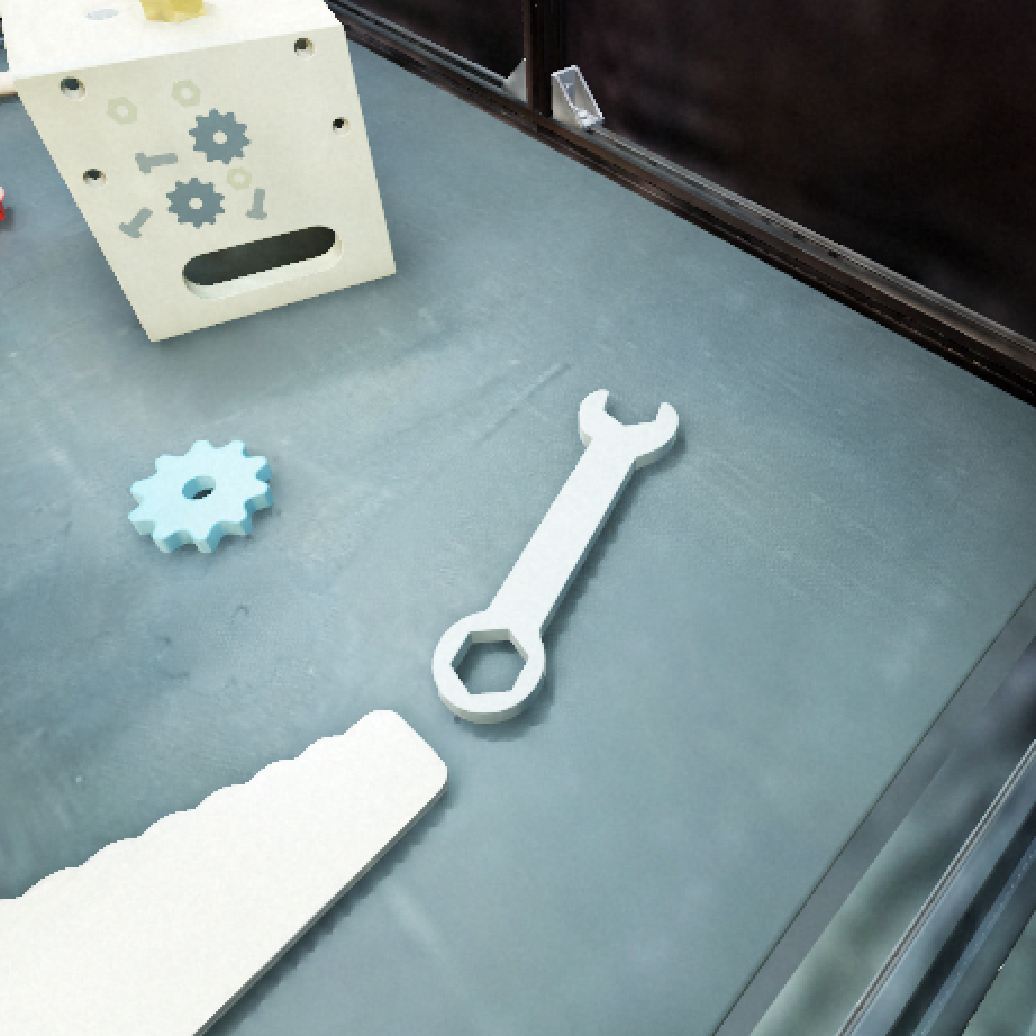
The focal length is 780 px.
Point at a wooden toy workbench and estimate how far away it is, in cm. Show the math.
Location: (140, 113)
Endpoints: (43, 141), (352, 74)
Apparent size = sqrt((352 - 43)^2 + (141 - 74)^2) = 316 px
True size ≈ 12.6 cm
Depth = focal length * true size / apparent size = 780 * 12.6 / 316 = 31.1 cm
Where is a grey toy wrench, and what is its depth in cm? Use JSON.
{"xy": [583, 524], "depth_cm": 30.8}
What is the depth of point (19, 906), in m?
0.220
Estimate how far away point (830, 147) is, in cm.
40.6
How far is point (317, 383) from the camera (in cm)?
37.2
